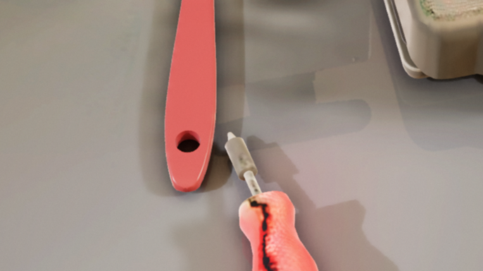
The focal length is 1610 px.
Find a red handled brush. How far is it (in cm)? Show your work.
Location: (187, 105)
Edges: (167, 94), (216, 96)
Apparent size = √((216 − 167)² + (96 − 94)²) = 49 px
Real size ≈ 1.8 cm
Depth = focal length × real size / apparent size = 1610 × 1.8 / 49 = 59.1 cm
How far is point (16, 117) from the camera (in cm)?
59.2
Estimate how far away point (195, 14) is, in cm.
60.4
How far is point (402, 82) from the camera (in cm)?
59.6
